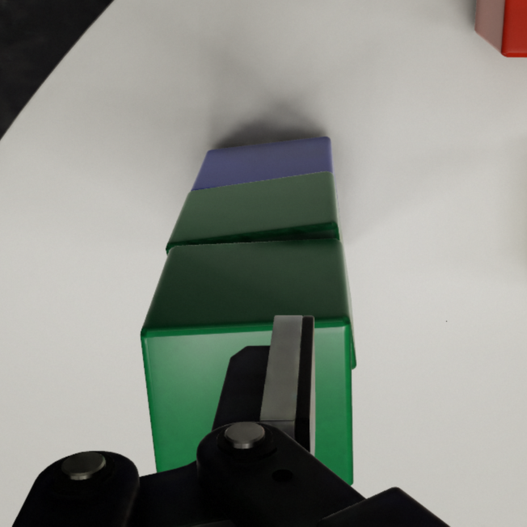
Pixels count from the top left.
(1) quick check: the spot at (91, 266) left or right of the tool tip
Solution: Left.
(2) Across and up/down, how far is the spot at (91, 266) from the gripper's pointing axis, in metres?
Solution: 0.133 m to the left; 0.059 m down.
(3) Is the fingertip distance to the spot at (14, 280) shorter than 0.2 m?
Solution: No.
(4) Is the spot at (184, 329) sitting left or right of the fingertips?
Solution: Left.
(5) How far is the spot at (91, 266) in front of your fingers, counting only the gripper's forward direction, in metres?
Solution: ~0.190 m.
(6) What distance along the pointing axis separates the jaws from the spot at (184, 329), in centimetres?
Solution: ~3.8 cm.
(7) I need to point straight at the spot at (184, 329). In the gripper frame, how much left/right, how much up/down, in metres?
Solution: 0.070 m to the left; 0.016 m down.
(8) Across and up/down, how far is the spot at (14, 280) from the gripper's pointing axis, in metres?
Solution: 0.166 m to the left; 0.065 m down.
